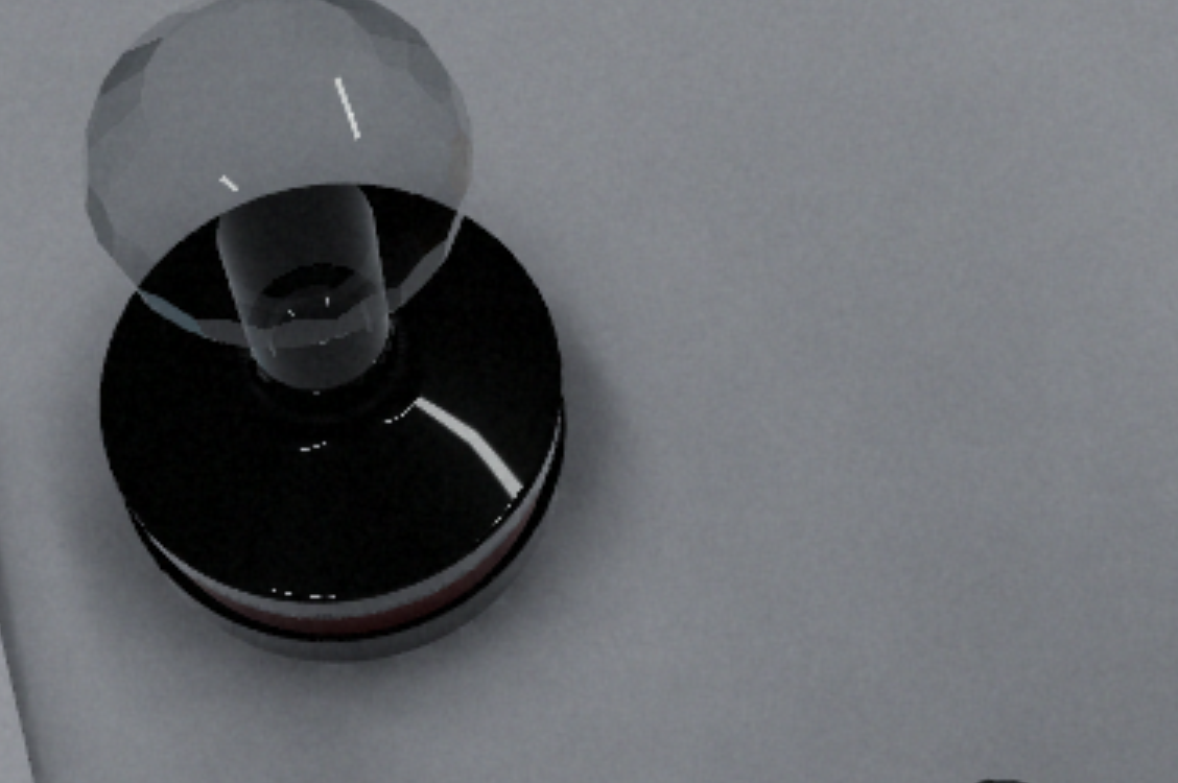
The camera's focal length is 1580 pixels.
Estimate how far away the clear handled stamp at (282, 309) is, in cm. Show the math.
True size ≈ 4.8 cm
Opposite edges: (119, 322), (538, 290)
Size in the image = √((538 − 119)² + (322 − 290)²) = 420 px
Distance = focal length × true size / size in the image = 1580 × 4.8 / 420 = 18.1 cm
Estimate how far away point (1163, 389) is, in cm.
19.6
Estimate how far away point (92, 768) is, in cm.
17.8
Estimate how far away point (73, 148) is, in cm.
22.1
